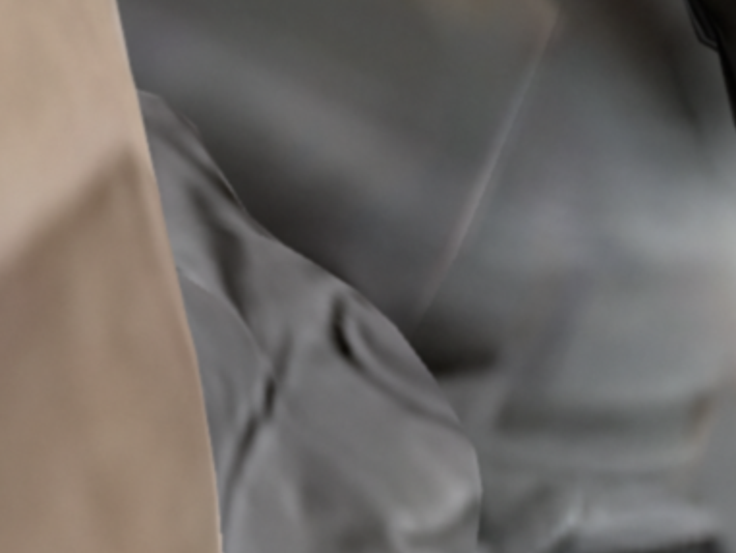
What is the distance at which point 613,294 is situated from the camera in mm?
326

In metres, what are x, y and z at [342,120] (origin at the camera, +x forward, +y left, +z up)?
(0.312, 0.003, 0.018)

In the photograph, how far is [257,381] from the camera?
0.269m

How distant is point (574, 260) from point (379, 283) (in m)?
0.025

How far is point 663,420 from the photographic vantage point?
0.339m

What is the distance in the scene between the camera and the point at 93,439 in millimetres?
176

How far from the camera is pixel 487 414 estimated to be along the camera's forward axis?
32.7cm

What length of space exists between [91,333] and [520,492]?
162 mm

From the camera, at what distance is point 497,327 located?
321mm

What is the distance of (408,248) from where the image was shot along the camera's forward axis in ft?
1.033

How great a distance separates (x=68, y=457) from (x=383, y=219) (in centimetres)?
14.1

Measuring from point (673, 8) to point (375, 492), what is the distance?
83 mm

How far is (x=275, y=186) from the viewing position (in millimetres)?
311

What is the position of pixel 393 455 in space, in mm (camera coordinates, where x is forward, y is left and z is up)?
(284, -3, -19)

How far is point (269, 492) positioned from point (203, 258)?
2.6 centimetres

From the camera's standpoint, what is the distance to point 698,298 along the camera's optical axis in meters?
0.333

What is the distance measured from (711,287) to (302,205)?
5.7cm

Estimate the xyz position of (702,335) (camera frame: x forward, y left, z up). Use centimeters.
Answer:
(33.5, -4.3, -0.8)
